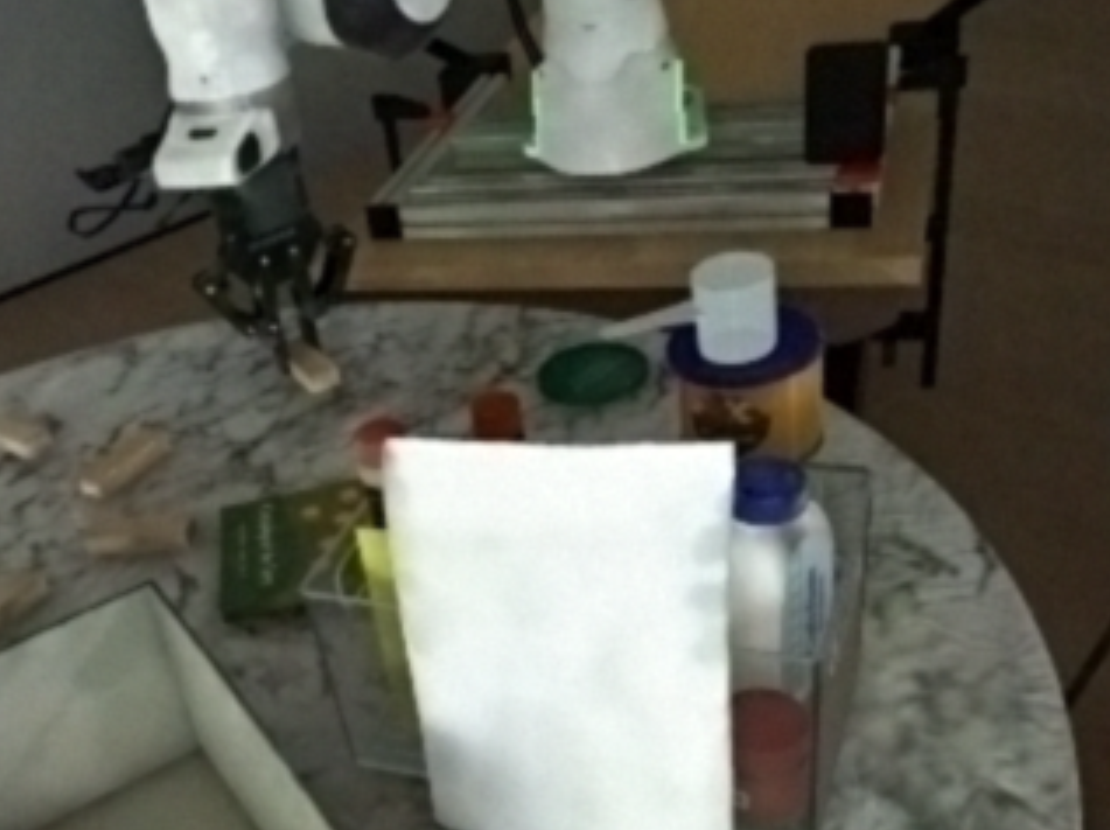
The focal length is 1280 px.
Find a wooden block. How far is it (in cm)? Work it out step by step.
Location: (124, 541)
Edge pixels: (84, 538), (195, 530)
Size in pixels = √((195 − 84)² + (538 − 530)²) = 111 px
Real size ≈ 8.0 cm
Distance from the camera = focal length × real size ÷ size in pixels = 1280 × 8.0 ÷ 111 = 92.3 cm
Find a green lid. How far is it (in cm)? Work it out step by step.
Location: (576, 379)
Edge pixels: (536, 374), (647, 374)
Size in pixels = 647 − 536 = 111 px
Real size ≈ 8.7 cm
Distance from the camera = focal length × real size ÷ size in pixels = 1280 × 8.7 ÷ 111 = 100.3 cm
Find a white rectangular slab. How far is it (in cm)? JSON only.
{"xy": [590, 548], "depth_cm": 50.8}
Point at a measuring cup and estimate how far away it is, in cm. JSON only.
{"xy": [747, 306], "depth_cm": 70.2}
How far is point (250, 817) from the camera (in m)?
0.68
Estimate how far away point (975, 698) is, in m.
0.67
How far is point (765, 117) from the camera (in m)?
1.36
